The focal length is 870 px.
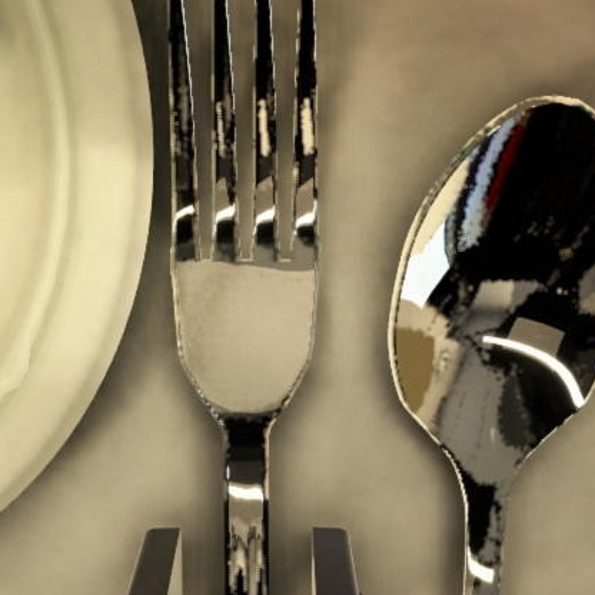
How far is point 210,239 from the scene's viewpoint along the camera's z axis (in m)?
0.144

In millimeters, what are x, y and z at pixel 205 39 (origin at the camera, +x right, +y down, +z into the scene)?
(-14, -40, 137)

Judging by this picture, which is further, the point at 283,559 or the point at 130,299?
the point at 283,559

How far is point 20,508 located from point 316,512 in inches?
2.09

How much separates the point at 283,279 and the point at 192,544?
0.052 meters

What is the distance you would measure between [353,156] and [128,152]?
0.124 ft

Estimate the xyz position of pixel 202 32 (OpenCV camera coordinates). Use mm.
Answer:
(-15, -41, 137)

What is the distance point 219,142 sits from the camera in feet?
0.444

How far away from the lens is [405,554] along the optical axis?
0.159 metres

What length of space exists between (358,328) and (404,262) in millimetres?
19

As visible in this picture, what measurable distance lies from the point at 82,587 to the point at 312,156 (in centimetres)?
8.9

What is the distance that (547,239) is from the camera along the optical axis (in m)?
0.136

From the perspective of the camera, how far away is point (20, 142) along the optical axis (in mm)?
134

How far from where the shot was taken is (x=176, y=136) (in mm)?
134

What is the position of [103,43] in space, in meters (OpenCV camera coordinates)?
(-0.027, -0.035, 0.120)

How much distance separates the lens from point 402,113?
141 millimetres

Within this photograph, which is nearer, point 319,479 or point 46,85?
point 46,85

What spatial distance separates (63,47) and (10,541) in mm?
88

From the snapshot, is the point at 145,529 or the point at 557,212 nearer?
the point at 557,212

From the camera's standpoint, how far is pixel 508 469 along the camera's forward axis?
5.86 inches

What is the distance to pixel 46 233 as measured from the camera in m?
0.131
